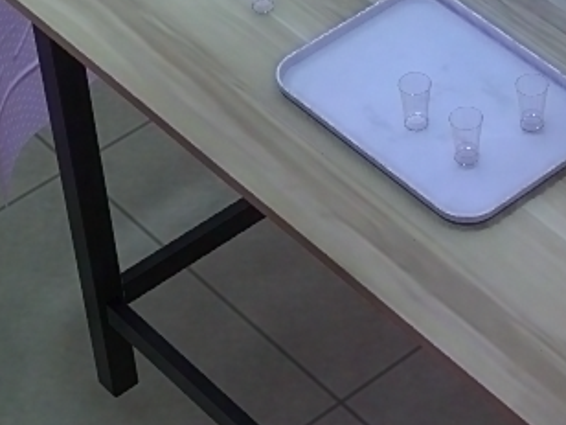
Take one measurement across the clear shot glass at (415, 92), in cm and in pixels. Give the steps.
True size ≈ 5.9 cm
Opposite edges: (415, 71), (415, 130)
Apparent size = 130 - 71 = 59 px
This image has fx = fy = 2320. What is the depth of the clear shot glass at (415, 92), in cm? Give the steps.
Depth = focal length · true size / apparent size = 2320 · 5.9 / 59 = 232.0 cm
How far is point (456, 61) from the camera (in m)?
2.401
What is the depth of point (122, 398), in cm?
302.9
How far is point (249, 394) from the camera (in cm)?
303.2
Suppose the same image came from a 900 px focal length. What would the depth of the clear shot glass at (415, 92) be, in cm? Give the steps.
Depth = focal length · true size / apparent size = 900 · 5.9 / 59 = 90.0 cm
